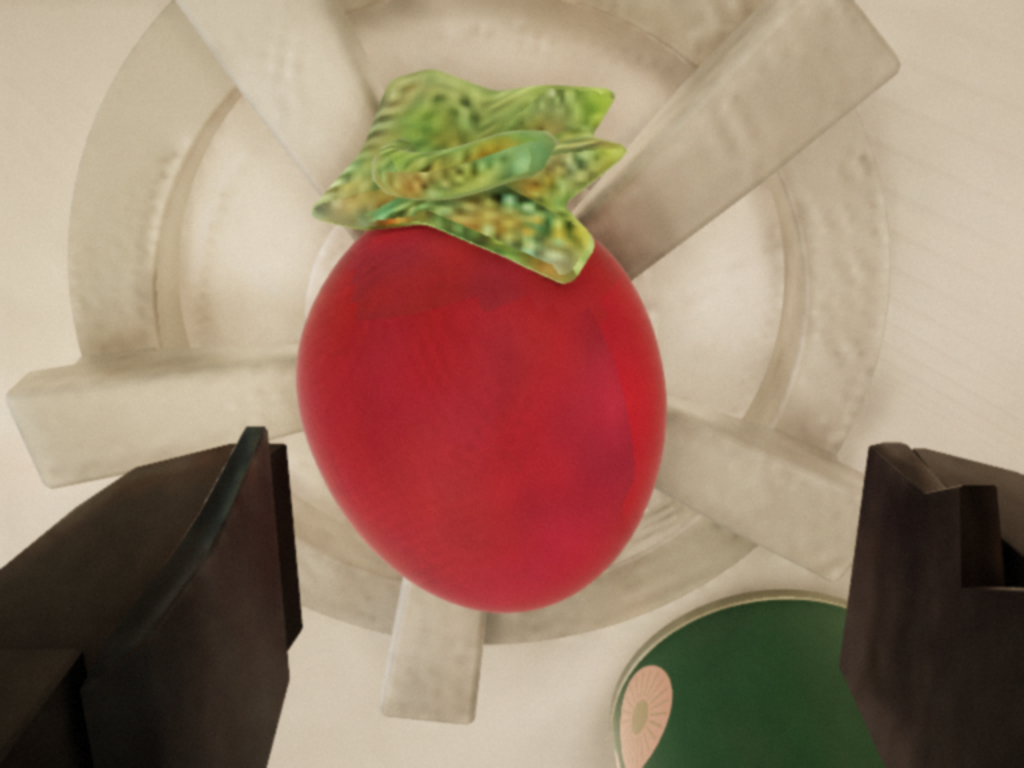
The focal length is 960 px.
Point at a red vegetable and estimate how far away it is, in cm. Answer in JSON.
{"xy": [442, 386], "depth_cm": 10.5}
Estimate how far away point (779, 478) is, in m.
0.150
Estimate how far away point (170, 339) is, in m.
0.157
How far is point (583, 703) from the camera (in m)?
0.205
